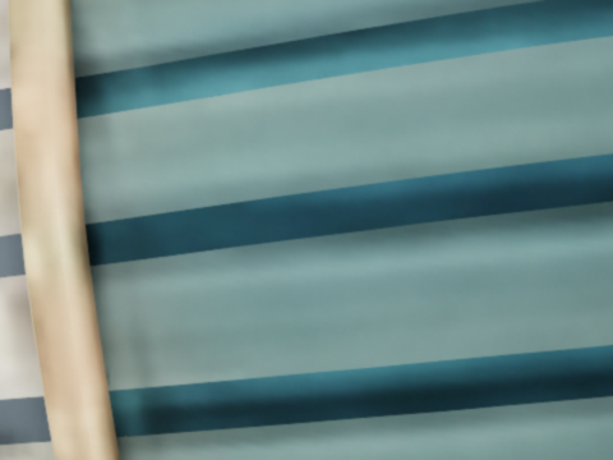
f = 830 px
How far away does the point at (x=68, y=70) sit from the point where this was shot? Answer in a sentence. In this image, the depth of the point at (x=68, y=70) is roughly 13.3 cm.
The point at (x=547, y=21) is how far from the camera? Tell me briefly. The depth of the point at (x=547, y=21) is 12.4 cm.
Distance of the point at (x=171, y=242) from the lens? Answer in a sentence. The estimated depth of the point at (x=171, y=242) from the camera is 12.9 cm.
Give me the range from the camera to the point at (x=448, y=336). Tell me briefly. The point at (x=448, y=336) is at a depth of 12.4 cm.
What distance separates the point at (x=496, y=248) from the camera? Answer in a sentence. The distance between the camera and the point at (x=496, y=248) comes out to 12.3 cm.
